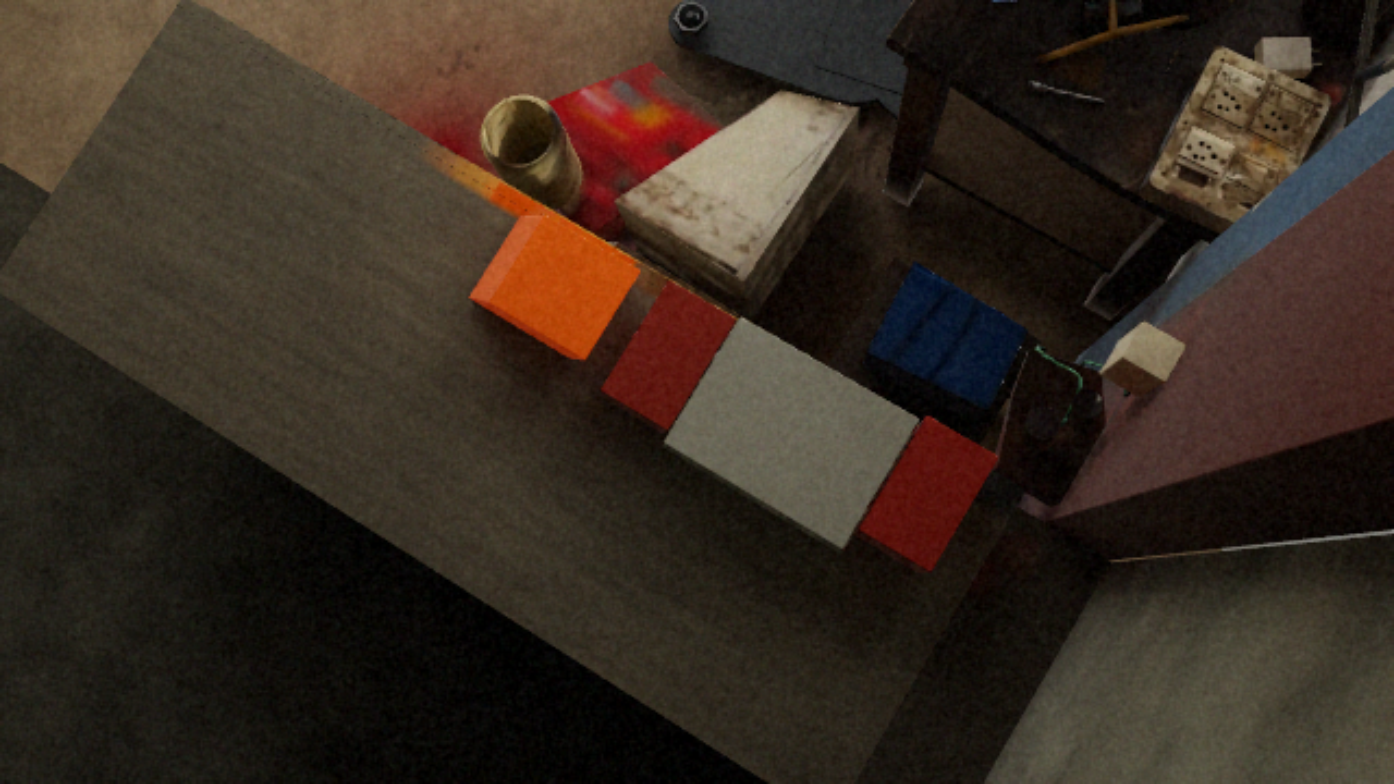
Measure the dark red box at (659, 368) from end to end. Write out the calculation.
True size ≈ 15.6 cm
Opposite edges: (631, 414), (703, 298)
Apparent size = √((703 − 631)² + (414 − 298)²) = 137 px
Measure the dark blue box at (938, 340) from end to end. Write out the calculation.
True size ≈ 18.2 cm
Opposite edges: (886, 313), (1006, 375)
Apparent size = √((1006 − 886)² + (375 − 313)²) = 135 px
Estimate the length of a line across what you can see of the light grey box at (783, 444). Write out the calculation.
True size ≈ 17.5 cm
Opposite edges: (750, 500), (830, 368)
Apparent size = √((830 − 750)² + (500 − 368)²) = 154 px
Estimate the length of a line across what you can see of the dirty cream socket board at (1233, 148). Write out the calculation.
True size ≈ 21.0 cm
Opposite edges: (1197, 222), (1273, 70)
Apparent size = √((1273 − 1197)² + (222 − 70)²) = 170 px
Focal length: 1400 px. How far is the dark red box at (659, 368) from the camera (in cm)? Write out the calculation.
Depth = focal length × true size / apparent size = 1400 × 15.6 / 137 = 159.4 cm
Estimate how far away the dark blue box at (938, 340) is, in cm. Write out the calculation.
Depth = focal length × true size / apparent size = 1400 × 18.2 / 135 = 188.7 cm
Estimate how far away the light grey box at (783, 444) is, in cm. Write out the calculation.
Depth = focal length × true size / apparent size = 1400 × 17.5 / 154 = 159.1 cm
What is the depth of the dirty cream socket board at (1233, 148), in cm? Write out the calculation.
Depth = focal length × true size / apparent size = 1400 × 21.0 / 170 = 172.9 cm
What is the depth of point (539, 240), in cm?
162.0
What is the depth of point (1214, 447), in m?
1.01
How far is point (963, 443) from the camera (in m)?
1.53
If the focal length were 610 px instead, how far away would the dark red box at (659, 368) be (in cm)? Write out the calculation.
Depth = focal length × true size / apparent size = 610 × 15.6 / 137 = 69.5 cm
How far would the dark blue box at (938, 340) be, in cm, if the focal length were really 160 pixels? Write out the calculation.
Depth = focal length × true size / apparent size = 160 × 18.2 / 135 = 21.6 cm
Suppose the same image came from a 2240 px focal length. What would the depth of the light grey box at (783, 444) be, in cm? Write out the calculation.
Depth = focal length × true size / apparent size = 2240 × 17.5 / 154 = 254.5 cm
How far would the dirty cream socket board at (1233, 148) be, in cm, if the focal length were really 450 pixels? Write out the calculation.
Depth = focal length × true size / apparent size = 450 × 21.0 / 170 = 55.6 cm
